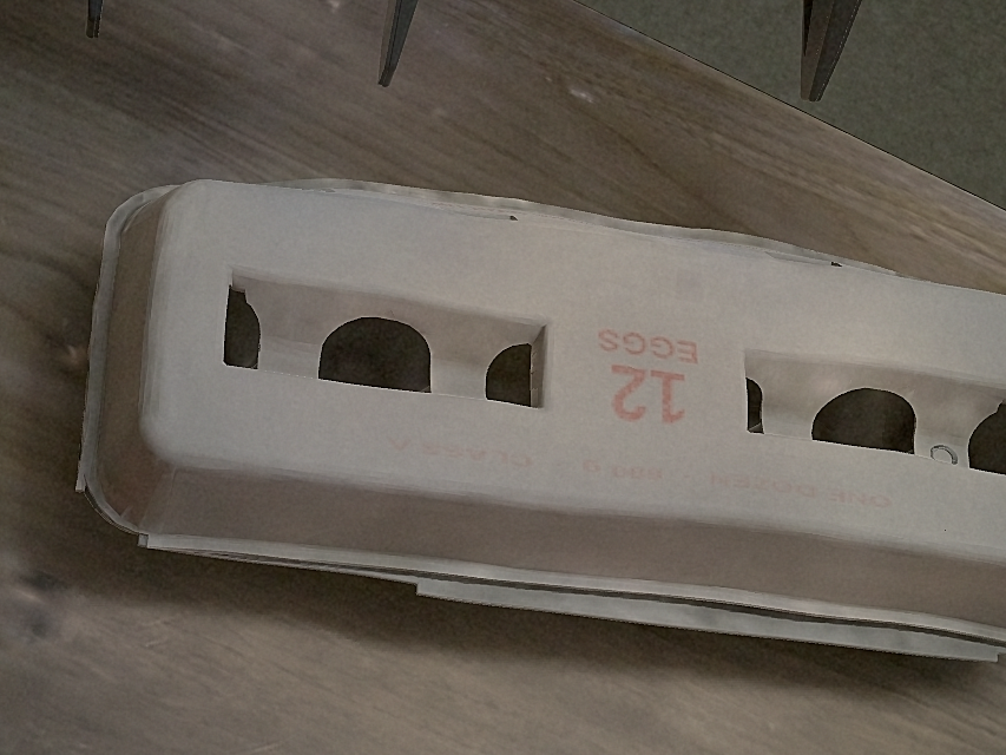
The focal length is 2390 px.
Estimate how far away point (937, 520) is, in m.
0.666
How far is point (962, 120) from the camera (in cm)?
198.7
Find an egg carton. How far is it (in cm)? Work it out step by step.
Position in the image: (455, 461)
Edges: (579, 615), (627, 220)
Size in pixels = √((627 − 579)² + (615 − 220)²) = 398 px
Real size ≈ 11.3 cm
Depth = focal length × real size ÷ size in pixels = 2390 × 11.3 ÷ 398 = 67.9 cm
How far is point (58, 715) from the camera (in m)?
0.646
